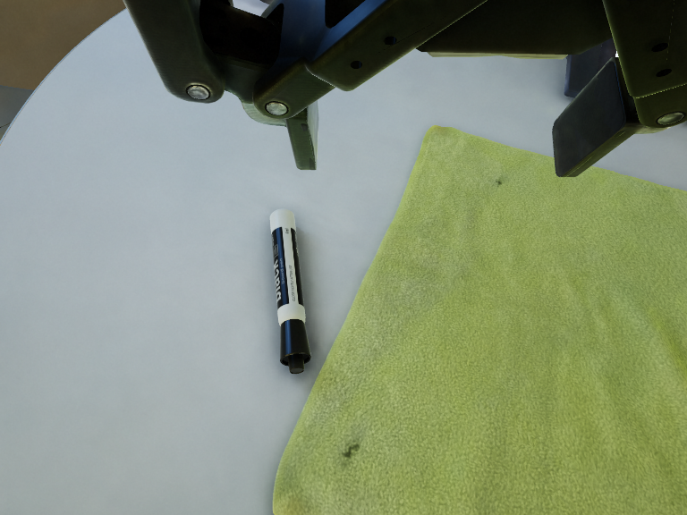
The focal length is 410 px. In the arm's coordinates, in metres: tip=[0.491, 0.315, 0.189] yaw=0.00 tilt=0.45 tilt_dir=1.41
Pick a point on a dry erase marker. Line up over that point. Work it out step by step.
Dry erase marker: pixel (287, 311)
Going straight down, the gripper lands at: (375, 328)
Gap right in the image ≈ -0.056 m
Gap up in the image ≈ 0.000 m
Image right, in the arm's axes = (cos(yaw), sin(yaw)) = (cos(0.00), sin(0.00)) = (1.000, 0.000)
Image up, in the arm's axes = (-sin(yaw), cos(yaw)) = (0.000, 1.000)
Move = gap right × image right + gap up × image up = -0.056 × (1.000, 0.000) + 0.000 × (0.000, 1.000) = (-0.056, 0.000) m
Target = tip + move = (0.491, 0.315) + (-0.056, 0.000) = (0.435, 0.315) m
Distance to move = √((-0.056)² + 0.000²) = 0.056 m
Lined up before moving (within 0.02 m)? 0.056 ≥ 0.02, so no
